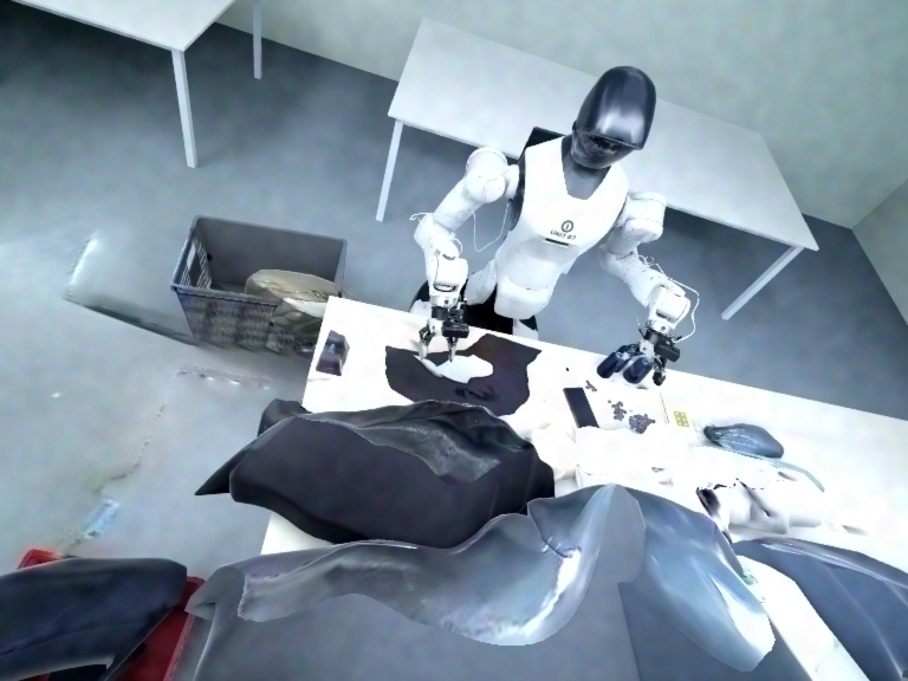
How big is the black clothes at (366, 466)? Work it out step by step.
Real size ≈ 75.3 cm
Opposite edges: (244, 454), (542, 485)
Size in the image = √((542 - 244)² + (485 - 454)²) = 300 px
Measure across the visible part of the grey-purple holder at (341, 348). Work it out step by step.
Real size ≈ 12.3 cm
Opposite edges: (327, 373), (340, 334)
Size in the image = √((340 - 327)² + (373 - 334)²) = 41 px
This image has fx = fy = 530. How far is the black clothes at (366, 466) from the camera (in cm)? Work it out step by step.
Depth = focal length · real size / size in the image = 530 · 75.3 / 300 = 133.0 cm
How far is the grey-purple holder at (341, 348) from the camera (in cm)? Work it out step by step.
Depth = focal length · real size / size in the image = 530 · 12.3 / 41 = 159.0 cm
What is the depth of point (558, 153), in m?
1.417
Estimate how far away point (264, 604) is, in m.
1.064
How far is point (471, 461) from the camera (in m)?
1.271
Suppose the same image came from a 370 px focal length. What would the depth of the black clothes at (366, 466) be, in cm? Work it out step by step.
Depth = focal length · real size / size in the image = 370 · 75.3 / 300 = 92.9 cm
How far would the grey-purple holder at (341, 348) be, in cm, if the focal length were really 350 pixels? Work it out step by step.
Depth = focal length · real size / size in the image = 350 · 12.3 / 41 = 105.0 cm
